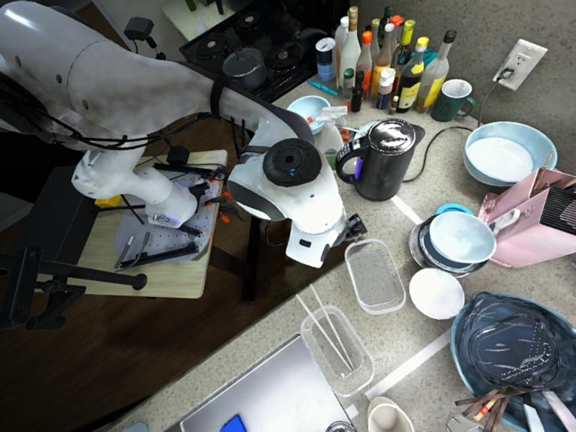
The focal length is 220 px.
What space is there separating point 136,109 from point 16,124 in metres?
0.200

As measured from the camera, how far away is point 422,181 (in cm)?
76.9

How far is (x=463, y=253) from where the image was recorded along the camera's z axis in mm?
611

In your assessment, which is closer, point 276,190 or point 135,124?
point 276,190

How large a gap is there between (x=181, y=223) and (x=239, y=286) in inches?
34.16

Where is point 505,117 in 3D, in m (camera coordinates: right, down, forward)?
(0.713, -0.323, 0.732)

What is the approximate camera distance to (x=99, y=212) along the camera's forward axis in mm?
1085

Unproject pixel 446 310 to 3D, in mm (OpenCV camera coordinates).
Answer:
(413, 245, 583)

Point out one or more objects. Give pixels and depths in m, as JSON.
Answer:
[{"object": "white handled knife", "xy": [529, 405], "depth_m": 0.454}, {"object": "black kettle", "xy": [382, 175], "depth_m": 0.635}, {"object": "glass lidded saucepan", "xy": [250, 61], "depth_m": 0.966}, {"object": "light blue bowl", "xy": [520, 131], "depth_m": 0.685}, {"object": "clear container", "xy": [379, 298], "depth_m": 0.654}, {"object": "socket", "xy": [530, 56], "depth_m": 0.590}]

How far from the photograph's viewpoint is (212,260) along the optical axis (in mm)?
1031

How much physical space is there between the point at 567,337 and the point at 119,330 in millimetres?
2310

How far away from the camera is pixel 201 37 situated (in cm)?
133.5

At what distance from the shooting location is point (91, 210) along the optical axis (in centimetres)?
103.8

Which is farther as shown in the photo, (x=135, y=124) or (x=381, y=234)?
(x=381, y=234)

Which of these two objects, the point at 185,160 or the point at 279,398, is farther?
the point at 185,160

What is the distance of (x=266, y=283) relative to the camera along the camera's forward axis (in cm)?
160.3

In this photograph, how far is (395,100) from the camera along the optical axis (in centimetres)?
83.6

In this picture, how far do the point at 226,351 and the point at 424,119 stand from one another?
3.532 feet
